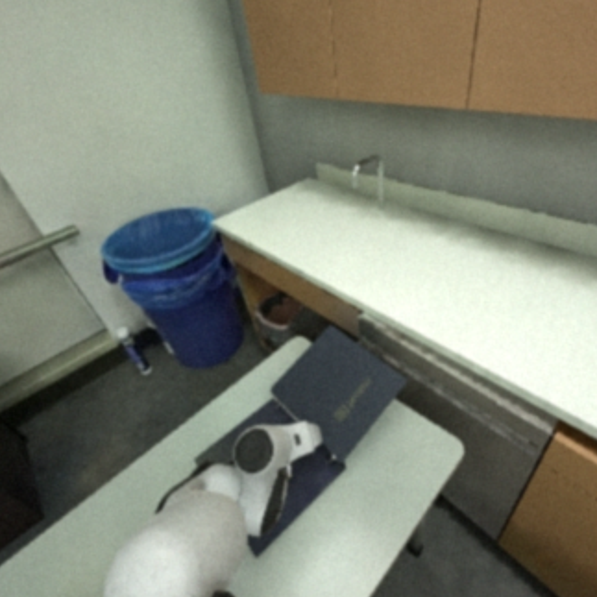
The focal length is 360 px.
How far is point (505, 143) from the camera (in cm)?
116.5
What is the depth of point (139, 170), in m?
1.87
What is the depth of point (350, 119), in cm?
160.5
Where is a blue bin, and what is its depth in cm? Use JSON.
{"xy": [180, 285], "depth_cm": 169.0}
